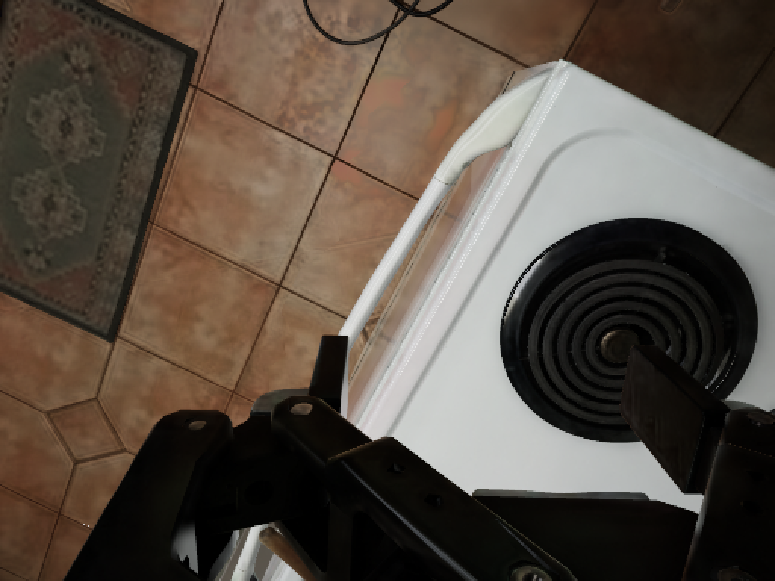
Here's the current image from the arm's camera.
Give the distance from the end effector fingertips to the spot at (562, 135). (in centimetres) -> 29 centimetres.
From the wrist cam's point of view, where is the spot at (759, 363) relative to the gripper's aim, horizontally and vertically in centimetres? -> 27 centimetres right, then 13 centimetres down.
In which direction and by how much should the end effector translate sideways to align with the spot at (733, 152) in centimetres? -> 22 centimetres right.
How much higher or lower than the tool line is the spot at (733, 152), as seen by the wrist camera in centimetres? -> 3 centimetres up.
